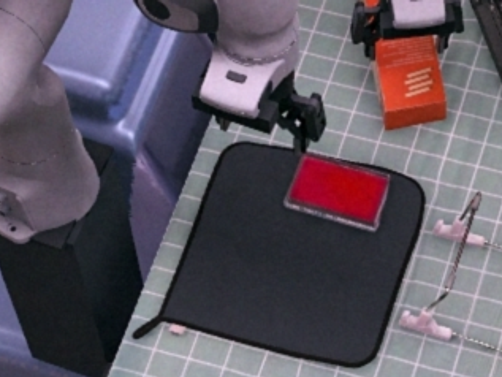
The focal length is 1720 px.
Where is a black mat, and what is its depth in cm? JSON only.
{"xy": [273, 298], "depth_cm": 222.2}
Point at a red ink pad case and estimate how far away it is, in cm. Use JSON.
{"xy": [349, 197], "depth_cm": 227.5}
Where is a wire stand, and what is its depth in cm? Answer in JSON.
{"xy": [444, 230], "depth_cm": 224.8}
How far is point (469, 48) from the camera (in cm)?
239.4
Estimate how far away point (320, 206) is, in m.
2.27
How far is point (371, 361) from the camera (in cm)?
217.8
